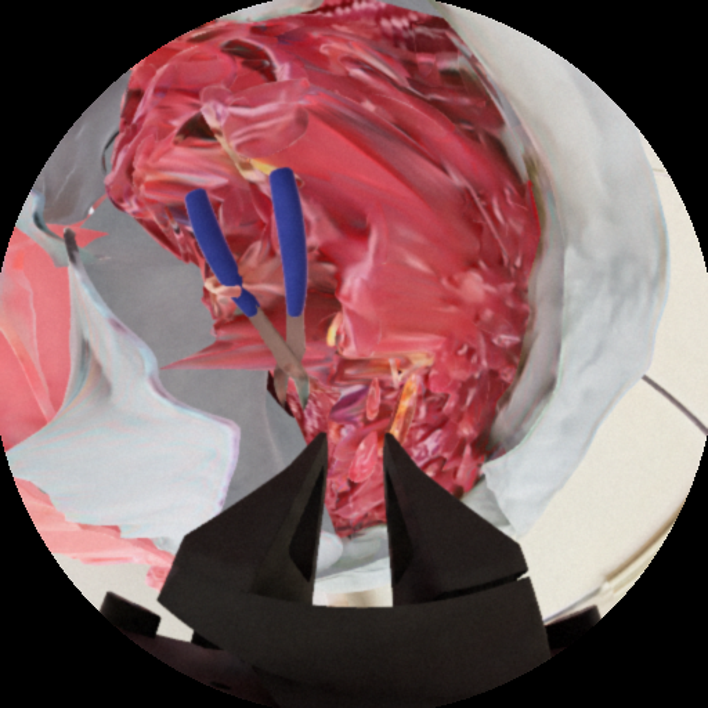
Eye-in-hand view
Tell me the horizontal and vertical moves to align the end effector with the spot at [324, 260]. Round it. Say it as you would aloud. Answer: Two centimetres to the left, seven centimetres up.
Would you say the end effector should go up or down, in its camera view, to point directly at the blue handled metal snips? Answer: Up.
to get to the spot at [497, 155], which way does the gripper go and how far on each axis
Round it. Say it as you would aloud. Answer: Eleven centimetres to the right, seventeen centimetres up, eleven centimetres forward.
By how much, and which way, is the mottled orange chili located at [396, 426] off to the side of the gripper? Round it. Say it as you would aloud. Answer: Four centimetres to the right.
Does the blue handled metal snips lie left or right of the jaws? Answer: Left.
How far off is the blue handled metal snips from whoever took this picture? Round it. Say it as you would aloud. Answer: Nine centimetres.
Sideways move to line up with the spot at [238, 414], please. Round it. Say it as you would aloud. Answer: Twelve centimetres to the left.
